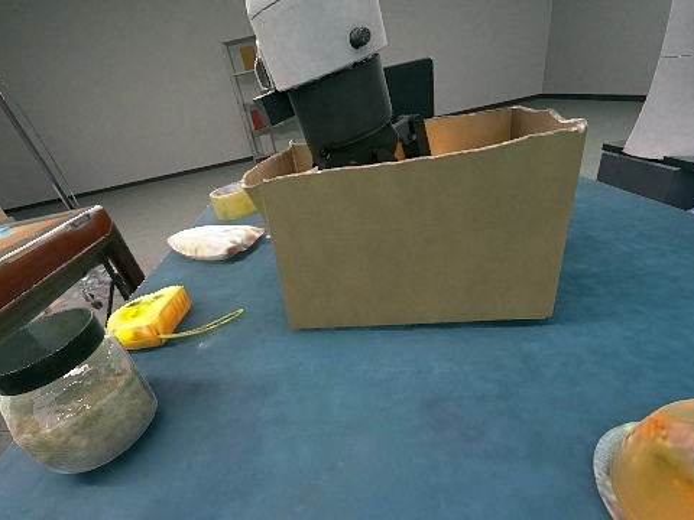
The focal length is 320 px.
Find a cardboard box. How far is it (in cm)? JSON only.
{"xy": [431, 252], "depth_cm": 24.5}
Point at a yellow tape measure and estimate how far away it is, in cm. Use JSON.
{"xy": [146, 311], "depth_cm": 34.5}
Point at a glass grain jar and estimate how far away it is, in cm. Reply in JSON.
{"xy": [87, 436], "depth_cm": 20.3}
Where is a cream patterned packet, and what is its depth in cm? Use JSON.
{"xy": [200, 241], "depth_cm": 50.5}
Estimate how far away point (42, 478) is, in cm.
23.2
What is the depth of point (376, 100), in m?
0.23
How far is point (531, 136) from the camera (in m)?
0.19
